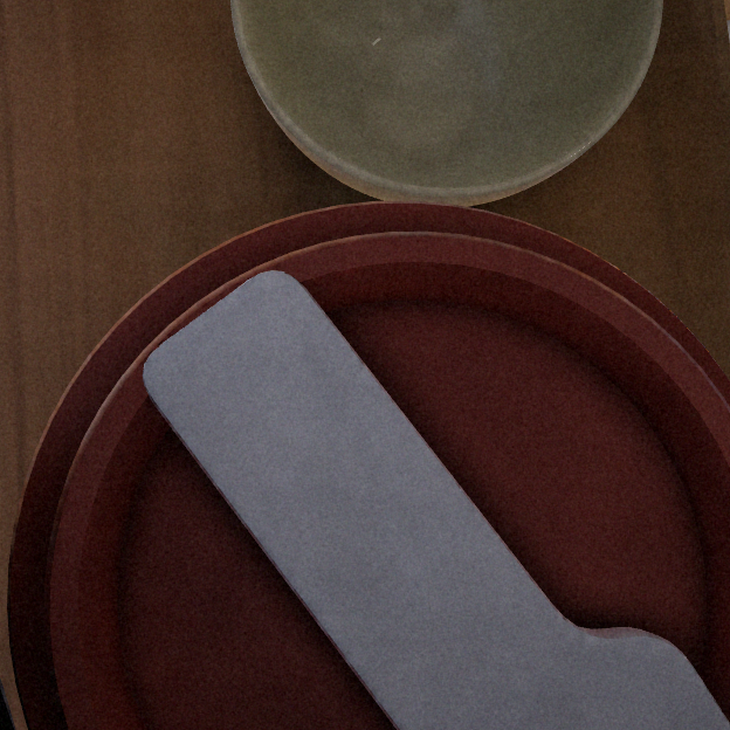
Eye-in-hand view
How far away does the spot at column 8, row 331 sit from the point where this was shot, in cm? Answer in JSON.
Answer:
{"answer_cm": 29}
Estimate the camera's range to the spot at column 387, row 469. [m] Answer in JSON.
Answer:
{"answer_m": 0.08}
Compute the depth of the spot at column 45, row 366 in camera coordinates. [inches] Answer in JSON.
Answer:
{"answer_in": 11}
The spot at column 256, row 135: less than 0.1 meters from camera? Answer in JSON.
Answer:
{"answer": false}
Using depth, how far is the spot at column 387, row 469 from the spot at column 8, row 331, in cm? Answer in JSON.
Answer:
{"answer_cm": 24}
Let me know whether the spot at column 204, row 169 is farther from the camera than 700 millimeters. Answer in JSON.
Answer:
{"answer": false}
